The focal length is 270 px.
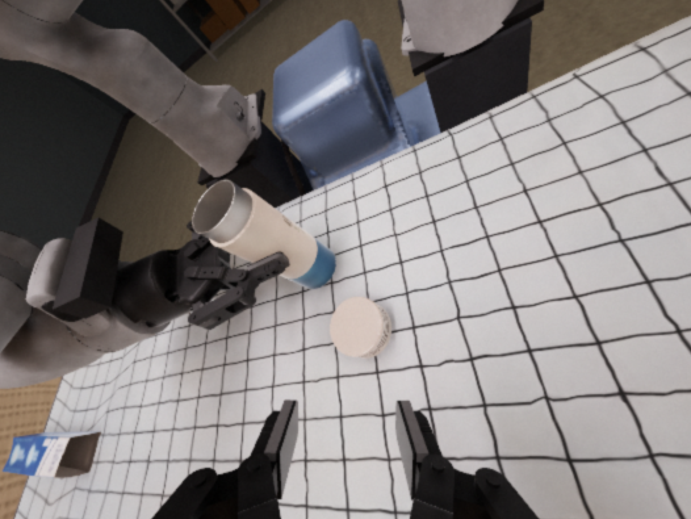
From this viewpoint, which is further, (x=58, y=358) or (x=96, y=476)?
(x=96, y=476)

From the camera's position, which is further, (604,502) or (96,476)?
(96,476)

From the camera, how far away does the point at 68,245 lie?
25.6 centimetres

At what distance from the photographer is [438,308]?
0.919ft

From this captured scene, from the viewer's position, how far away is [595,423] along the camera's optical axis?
0.643 ft

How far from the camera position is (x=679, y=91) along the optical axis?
0.243m

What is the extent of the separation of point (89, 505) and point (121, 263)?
43.1 cm

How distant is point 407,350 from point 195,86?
0.576 m

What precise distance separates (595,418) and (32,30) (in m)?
0.750

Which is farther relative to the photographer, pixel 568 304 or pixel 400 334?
pixel 400 334

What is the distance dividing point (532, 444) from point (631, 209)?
213 millimetres

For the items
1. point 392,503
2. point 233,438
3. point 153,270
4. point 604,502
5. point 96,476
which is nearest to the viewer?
point 604,502

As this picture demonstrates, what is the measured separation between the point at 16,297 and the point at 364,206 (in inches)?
14.16

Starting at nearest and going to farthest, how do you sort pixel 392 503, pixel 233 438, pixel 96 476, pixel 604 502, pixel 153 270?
pixel 604 502, pixel 392 503, pixel 153 270, pixel 233 438, pixel 96 476

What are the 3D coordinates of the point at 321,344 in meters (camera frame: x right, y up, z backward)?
(-0.029, -0.103, -0.330)

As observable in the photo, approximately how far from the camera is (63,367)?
0.289m

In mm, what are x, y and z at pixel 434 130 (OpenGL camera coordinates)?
(267, 385, -811)

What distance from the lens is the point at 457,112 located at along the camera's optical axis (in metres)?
0.468

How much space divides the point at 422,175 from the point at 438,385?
0.244m

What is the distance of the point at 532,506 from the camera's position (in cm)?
19.6

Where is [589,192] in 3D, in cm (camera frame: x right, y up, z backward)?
(22.7, 6.2, -25.0)

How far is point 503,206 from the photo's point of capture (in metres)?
0.284

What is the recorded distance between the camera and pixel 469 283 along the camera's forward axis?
10.77 inches
